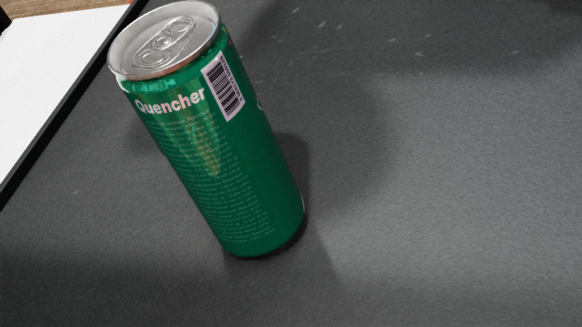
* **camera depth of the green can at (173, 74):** 27 cm
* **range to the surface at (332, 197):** 37 cm
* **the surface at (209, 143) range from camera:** 29 cm
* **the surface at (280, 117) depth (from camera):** 43 cm
